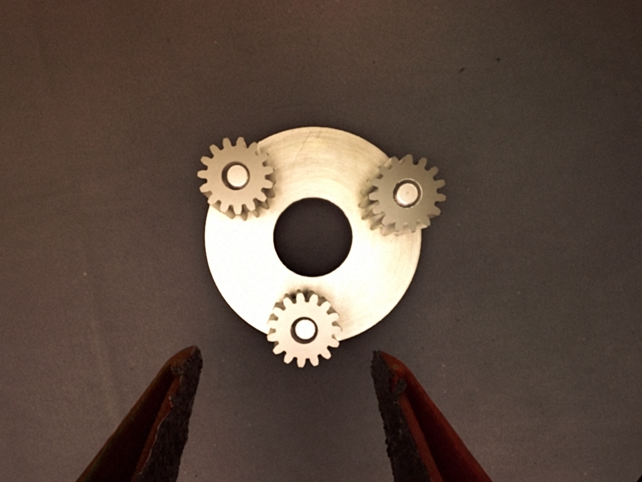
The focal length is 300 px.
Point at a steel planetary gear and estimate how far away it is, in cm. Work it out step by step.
Location: (405, 218)
Endpoints: (375, 170), (430, 224)
Size in pixels = sqrt((430 - 375)**2 + (224 - 170)**2) = 77 px
Actual size ~ 4.2 cm
Depth = focal length * actual size / size in pixels = 300 * 4.2 / 77 = 16.4 cm
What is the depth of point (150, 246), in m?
0.20
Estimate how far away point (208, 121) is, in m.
0.20
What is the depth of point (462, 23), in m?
0.19
